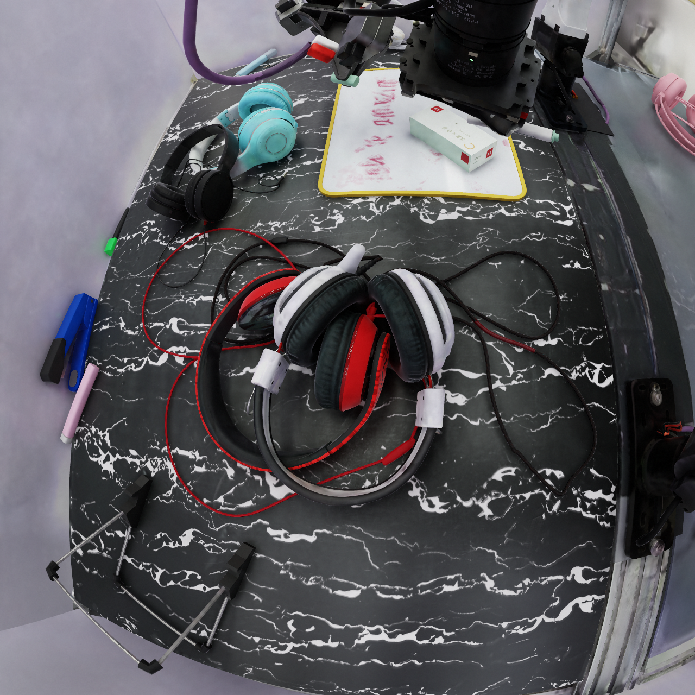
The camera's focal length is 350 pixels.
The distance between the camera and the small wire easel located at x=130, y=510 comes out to 32 centimetres.
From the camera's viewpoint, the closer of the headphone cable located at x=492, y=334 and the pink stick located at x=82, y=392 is the headphone cable.
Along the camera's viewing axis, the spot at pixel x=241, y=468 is 34 centimetres out.
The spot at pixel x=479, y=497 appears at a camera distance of 29 centimetres.
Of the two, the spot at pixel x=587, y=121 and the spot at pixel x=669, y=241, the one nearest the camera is the spot at pixel x=669, y=241.
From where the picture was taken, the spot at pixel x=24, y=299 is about 33 centimetres away.
